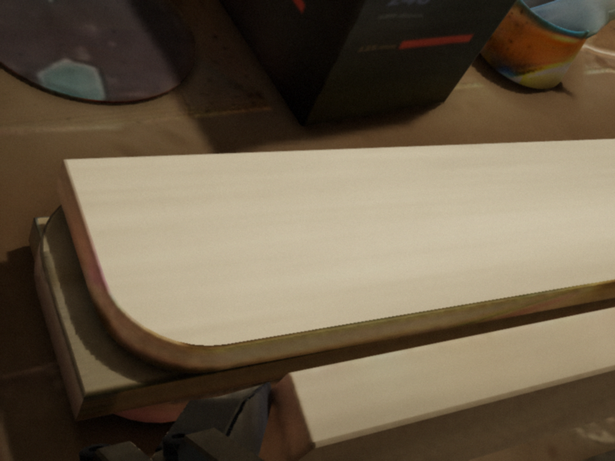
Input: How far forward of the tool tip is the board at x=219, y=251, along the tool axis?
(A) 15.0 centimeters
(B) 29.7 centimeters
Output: A
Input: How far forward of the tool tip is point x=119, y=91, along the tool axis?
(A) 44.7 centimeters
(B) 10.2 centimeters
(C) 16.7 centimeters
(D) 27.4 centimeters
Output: D
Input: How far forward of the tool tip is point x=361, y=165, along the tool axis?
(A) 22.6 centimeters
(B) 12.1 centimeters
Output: A
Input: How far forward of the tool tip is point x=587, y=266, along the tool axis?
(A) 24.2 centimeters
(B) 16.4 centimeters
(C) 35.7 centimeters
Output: A
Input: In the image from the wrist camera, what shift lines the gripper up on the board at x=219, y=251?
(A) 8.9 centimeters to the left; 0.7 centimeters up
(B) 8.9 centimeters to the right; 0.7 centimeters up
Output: A
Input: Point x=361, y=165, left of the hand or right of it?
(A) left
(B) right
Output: A
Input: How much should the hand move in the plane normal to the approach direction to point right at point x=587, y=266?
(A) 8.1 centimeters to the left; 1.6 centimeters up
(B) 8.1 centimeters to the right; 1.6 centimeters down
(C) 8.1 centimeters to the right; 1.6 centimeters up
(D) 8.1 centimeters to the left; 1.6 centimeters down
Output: B
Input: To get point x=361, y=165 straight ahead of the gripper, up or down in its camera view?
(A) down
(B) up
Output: B
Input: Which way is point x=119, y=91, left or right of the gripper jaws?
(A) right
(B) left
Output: B
